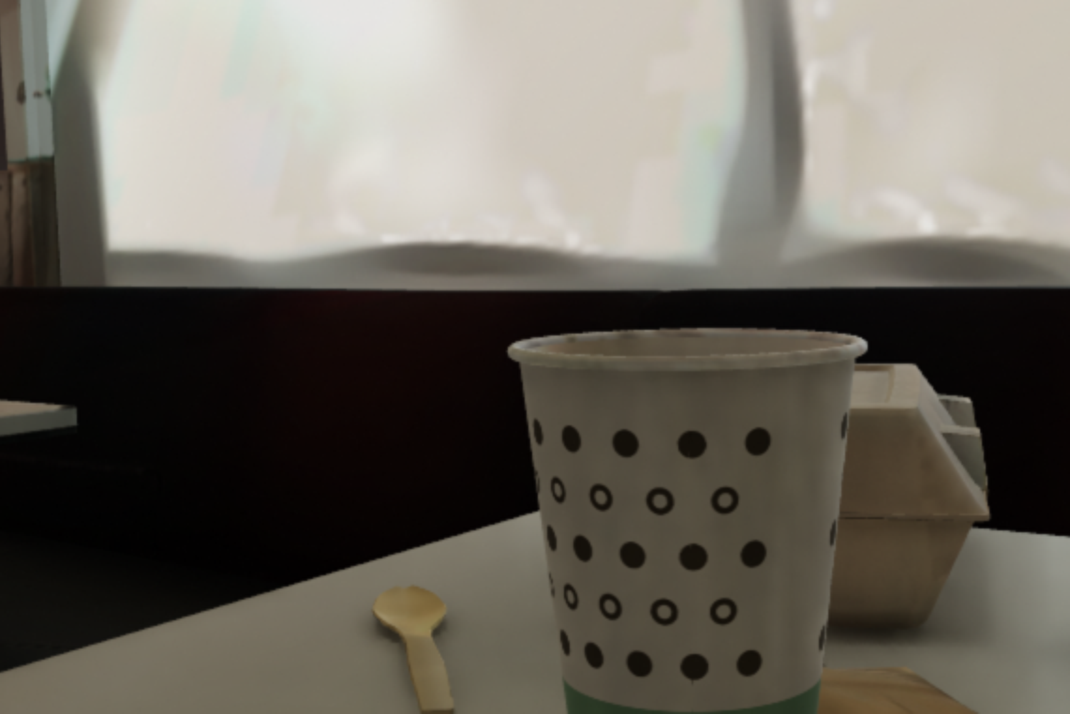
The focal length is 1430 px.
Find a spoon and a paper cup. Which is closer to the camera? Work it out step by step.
Spoon: pixel (428, 683), depth ≈ 44.2 cm
Paper cup: pixel (705, 619), depth ≈ 32.4 cm
Depths: 32.4 < 44.2
Closer to the camera: paper cup
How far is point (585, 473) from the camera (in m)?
0.327
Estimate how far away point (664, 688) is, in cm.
32.8
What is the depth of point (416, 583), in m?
0.582
